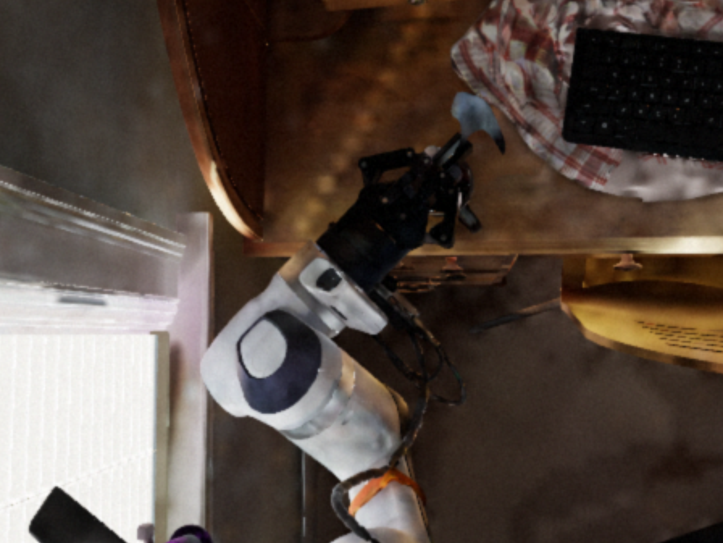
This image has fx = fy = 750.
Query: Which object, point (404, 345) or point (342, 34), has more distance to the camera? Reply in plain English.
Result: Comparing point (404, 345) with point (342, 34), the object at greater depth is point (404, 345).
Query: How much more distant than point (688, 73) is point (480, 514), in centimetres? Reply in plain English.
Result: Measured from the camera, point (480, 514) sits behind point (688, 73) by 72.5 cm.
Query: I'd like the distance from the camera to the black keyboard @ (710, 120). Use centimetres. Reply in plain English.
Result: From where the picture was taken, the black keyboard @ (710, 120) is about 86.6 cm away.
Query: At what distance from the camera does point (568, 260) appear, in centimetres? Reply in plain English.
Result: Looking through the camera, point (568, 260) is about 122.9 cm away.
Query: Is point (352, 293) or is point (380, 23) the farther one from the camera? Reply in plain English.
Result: Checking point (352, 293) against point (380, 23), the farther from the camera turns out to be point (380, 23).
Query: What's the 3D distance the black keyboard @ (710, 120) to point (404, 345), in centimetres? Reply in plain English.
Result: The distance of the black keyboard @ (710, 120) from point (404, 345) is about 90.0 cm.
